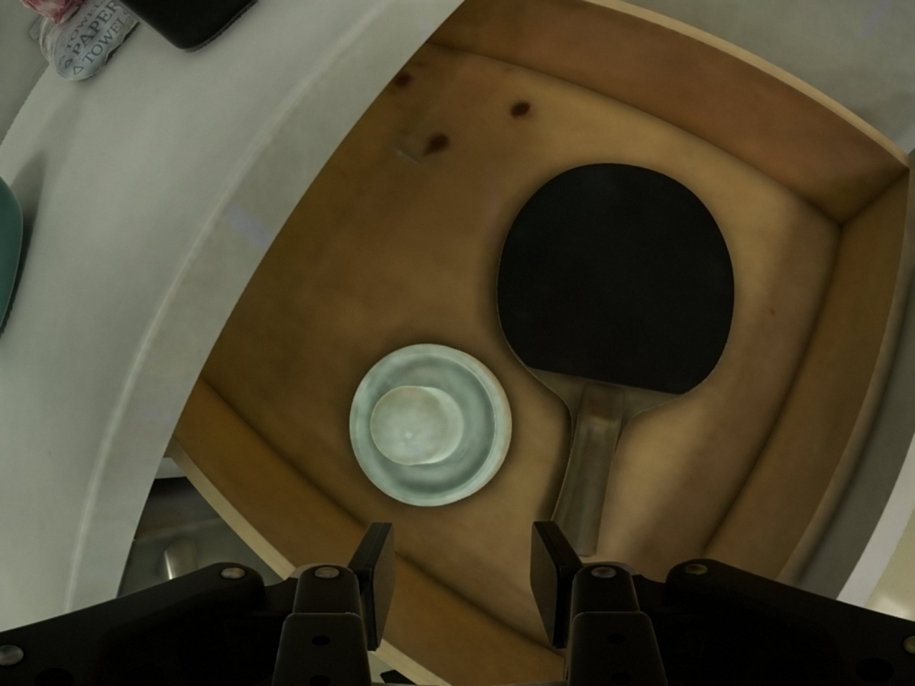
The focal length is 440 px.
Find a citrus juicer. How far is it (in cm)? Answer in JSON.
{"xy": [415, 444], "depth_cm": 21.3}
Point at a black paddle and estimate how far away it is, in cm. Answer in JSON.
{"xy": [640, 273], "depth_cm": 24.9}
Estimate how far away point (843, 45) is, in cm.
15.9
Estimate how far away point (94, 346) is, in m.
0.152
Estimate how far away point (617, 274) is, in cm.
25.2
